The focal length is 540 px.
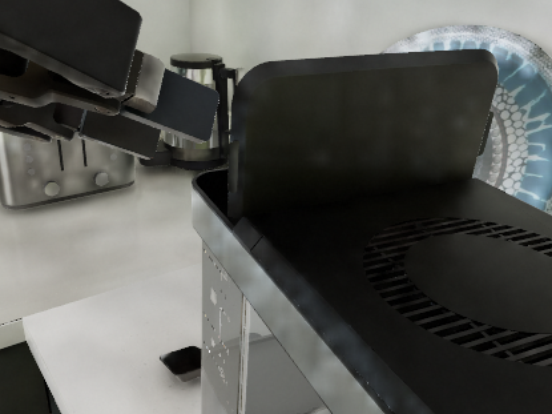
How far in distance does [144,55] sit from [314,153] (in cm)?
12.6

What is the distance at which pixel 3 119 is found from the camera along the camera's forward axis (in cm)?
21.0

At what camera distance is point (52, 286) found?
0.798 metres

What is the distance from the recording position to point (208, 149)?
48.62 inches

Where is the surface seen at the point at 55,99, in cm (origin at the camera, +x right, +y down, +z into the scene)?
(-7.8, -3.8, 18.4)

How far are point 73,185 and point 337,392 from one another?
0.975 metres

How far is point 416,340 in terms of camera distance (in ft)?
0.664

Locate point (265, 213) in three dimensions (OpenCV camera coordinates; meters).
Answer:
(-0.006, 0.004, 0.288)

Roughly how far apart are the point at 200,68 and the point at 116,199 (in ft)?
1.111

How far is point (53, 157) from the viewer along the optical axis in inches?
40.27

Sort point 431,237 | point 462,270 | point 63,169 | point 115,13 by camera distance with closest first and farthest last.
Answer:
point 115,13
point 462,270
point 431,237
point 63,169

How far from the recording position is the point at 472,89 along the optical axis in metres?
0.322

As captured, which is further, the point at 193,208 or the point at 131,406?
the point at 131,406

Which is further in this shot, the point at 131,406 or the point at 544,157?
the point at 544,157

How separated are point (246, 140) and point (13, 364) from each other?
0.672m

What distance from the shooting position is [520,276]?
24.8 centimetres

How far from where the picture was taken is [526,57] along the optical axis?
2.518 ft

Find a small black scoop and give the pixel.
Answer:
(190, 360)
